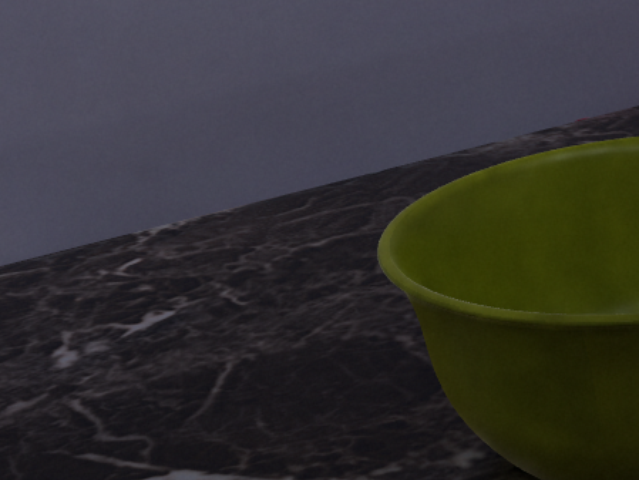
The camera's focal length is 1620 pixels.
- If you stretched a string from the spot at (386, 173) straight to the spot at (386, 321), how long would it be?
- My estimate is 0.141 m.
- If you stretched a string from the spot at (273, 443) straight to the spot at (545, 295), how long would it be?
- My estimate is 0.074 m.
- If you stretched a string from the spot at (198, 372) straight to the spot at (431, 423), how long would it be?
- My estimate is 0.078 m.
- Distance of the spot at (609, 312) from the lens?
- The spot at (609, 312) sits about 0.388 m away.
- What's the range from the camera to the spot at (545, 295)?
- The spot at (545, 295) sits about 0.387 m away.
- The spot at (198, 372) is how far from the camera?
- Somewhere near 0.429 m.
